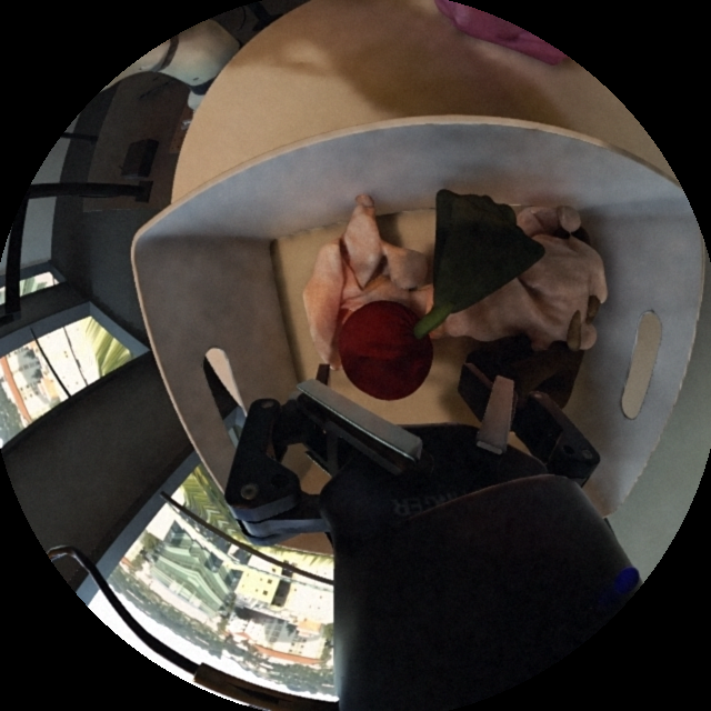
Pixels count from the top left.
### Depth reading at the surface at (243, 333) in meters?
About 0.214m.

### the surface at (601, 334) further from lens than the surface at (223, 141)
(Y/N)
N.

### The surface at (280, 494): more than 0.1m from the lens or not? (Y/N)
N.

### Tell me how far it is between the surface at (243, 333) and the surface at (223, 141). [meters]
About 0.253m.

### Could you check which is nearer to the camera, the surface at (293, 313) or the surface at (477, 144)?
The surface at (477, 144).

### camera to the surface at (509, 236) distance pls
[meters]
About 0.108m.

